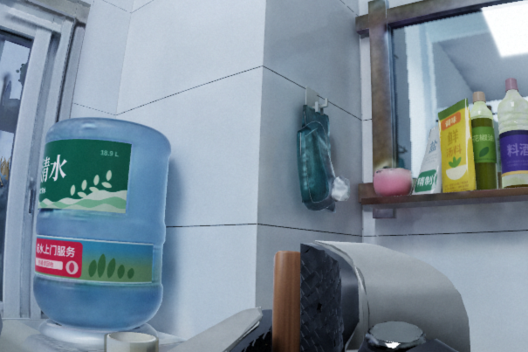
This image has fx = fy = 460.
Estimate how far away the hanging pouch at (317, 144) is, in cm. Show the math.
True span ≈ 22.5 cm
Endpoints: (311, 107), (329, 212)
Apparent span = √((329 - 311)² + (212 - 107)²) = 107 px
Distance = focal length × true span / apparent span = 460 × 22.5 / 107 = 96.7 cm
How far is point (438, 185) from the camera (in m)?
0.969
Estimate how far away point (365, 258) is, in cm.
7.3
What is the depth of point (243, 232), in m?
0.829
